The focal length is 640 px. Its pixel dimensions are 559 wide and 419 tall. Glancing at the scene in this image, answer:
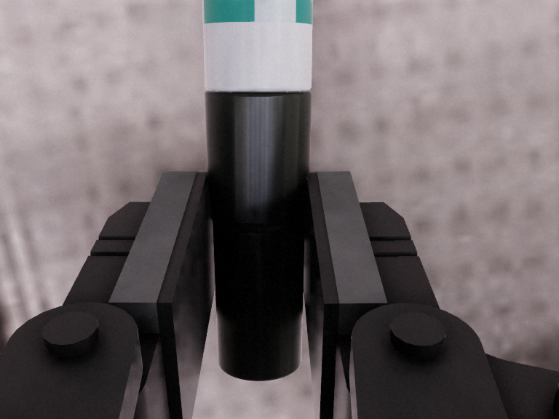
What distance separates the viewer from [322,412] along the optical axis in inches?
2.90

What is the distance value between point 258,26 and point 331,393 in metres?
0.048

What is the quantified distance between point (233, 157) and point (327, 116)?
1.93 inches

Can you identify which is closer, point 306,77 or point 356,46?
point 306,77

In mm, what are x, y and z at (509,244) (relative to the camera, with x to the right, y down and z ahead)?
(51, 8, 141)

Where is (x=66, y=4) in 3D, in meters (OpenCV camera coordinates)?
(-0.043, -0.041, 0.129)

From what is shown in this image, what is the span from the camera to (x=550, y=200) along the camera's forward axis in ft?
0.455

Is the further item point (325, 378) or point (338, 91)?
point (338, 91)

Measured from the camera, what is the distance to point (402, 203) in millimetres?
139

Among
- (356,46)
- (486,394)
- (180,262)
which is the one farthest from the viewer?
(356,46)

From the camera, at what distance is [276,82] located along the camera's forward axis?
88mm

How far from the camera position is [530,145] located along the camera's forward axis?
5.36 inches

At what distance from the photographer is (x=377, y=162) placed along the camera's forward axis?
0.448ft

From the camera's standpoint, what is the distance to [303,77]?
0.090m

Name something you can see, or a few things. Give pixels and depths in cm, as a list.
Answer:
- black cylinder (260, 316): 9.6 cm

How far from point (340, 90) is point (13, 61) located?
6.7cm

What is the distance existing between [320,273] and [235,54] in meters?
0.034

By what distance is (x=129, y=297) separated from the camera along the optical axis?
0.222 ft
